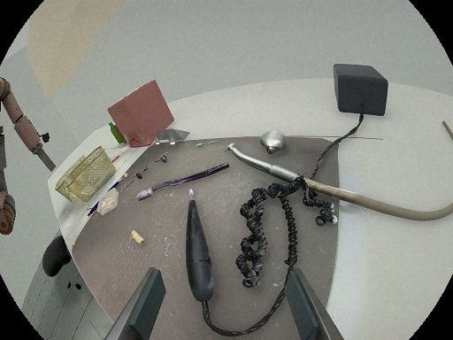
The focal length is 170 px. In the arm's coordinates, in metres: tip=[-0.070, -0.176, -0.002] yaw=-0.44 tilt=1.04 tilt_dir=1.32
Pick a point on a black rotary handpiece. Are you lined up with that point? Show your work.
Black rotary handpiece: at (196, 236)
Going straight down, the gripper lands at: (250, 296)
Gap right in the picture ≈ -0.055 m
Gap up in the picture ≈ 0.069 m
Picture right, in the arm's axes = (cos(yaw), sin(yaw)) = (cos(-0.44), sin(-0.44)) = (0.905, -0.426)
Picture up, in the arm's axes = (-sin(yaw), cos(yaw)) = (0.426, 0.905)
Move = gap right * picture right + gap up * picture up = -0.055 * (0.905, -0.426) + 0.069 * (0.426, 0.905) = (-0.020, 0.086) m
Goal = tip + move = (-0.070, -0.176) + (-0.020, 0.086) = (-0.090, -0.090) m
Distance to move = sqrt((-0.020)^2 + 0.086^2) = 0.088 m
Lined up (within 0.02 m)? 0.088 >= 0.02, so no
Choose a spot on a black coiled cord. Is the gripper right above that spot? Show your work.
Black coiled cord: at (326, 212)
Going straight down, the gripper lands at: (250, 296)
Gap right in the picture ≈ 0.097 m
Gap up in the picture ≈ 0.073 m
Picture right, in the arm's axes = (cos(yaw), sin(yaw)) = (cos(-0.44), sin(-0.44)) = (0.905, -0.426)
Picture up, in the arm's axes = (-sin(yaw), cos(yaw)) = (0.426, 0.905)
Move = gap right * picture right + gap up * picture up = 0.097 * (0.905, -0.426) + 0.073 * (0.426, 0.905) = (0.119, 0.025) m
Goal = tip + move = (-0.070, -0.176) + (0.119, 0.025) = (0.049, -0.151) m
Distance to move = sqrt(0.119^2 + 0.025^2) = 0.122 m
Lined up (within 0.02 m)? 0.122 >= 0.02, so no
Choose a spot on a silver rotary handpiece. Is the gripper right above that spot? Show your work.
Silver rotary handpiece: at (265, 168)
Going straight down, the gripper lands at: (250, 296)
Gap right in the picture ≈ 0.039 m
Gap up in the picture ≈ 0.169 m
Picture right, in the arm's axes = (cos(yaw), sin(yaw)) = (cos(-0.44), sin(-0.44)) = (0.905, -0.426)
Picture up, in the arm's axes = (-sin(yaw), cos(yaw)) = (0.426, 0.905)
Move = gap right * picture right + gap up * picture up = 0.039 * (0.905, -0.426) + 0.169 * (0.426, 0.905) = (0.107, 0.136) m
Goal = tip + move = (-0.070, -0.176) + (0.107, 0.136) = (0.037, -0.040) m
Distance to move = sqrt(0.107^2 + 0.136^2) = 0.173 m
Lined up (within 0.02 m)? 0.173 >= 0.02, so no
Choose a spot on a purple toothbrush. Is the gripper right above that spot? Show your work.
Purple toothbrush: at (149, 191)
Going straight down, the gripper lands at: (250, 296)
Gap right in the picture ≈ -0.176 m
Gap up in the picture ≈ 0.179 m
Picture right, in the arm's axes = (cos(yaw), sin(yaw)) = (cos(-0.44), sin(-0.44)) = (0.905, -0.426)
Picture up, in the arm's axes = (-sin(yaw), cos(yaw)) = (0.426, 0.905)
Move = gap right * picture right + gap up * picture up = -0.176 * (0.905, -0.426) + 0.179 * (0.426, 0.905) = (-0.083, 0.237) m
Goal = tip + move = (-0.070, -0.176) + (-0.083, 0.237) = (-0.153, 0.061) m
Distance to move = sqrt((-0.083)^2 + 0.237^2) = 0.251 m
Lined up (within 0.02 m)? 0.251 >= 0.02, so no
